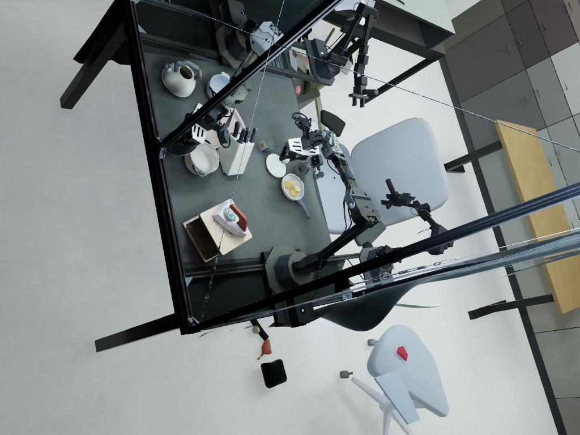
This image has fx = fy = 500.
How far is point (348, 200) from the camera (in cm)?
156.8
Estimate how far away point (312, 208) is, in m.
2.085
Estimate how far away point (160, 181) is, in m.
1.635
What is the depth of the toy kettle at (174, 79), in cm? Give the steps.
Real size ≈ 13.5 cm
Edges: (161, 79), (200, 79)
Size in pixels = 200 - 161 = 39 px
Distance from the camera = focal length × real size / size in pixels = 500 × 13.5 / 39 = 173.1 cm
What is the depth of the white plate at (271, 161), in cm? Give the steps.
Real size ≈ 10.3 cm
Edges: (268, 155), (283, 176)
Size in pixels = √((283 - 268)² + (176 - 155)²) = 26 px
Distance from the camera = focal length × real size / size in pixels = 500 × 10.3 / 26 = 198.1 cm
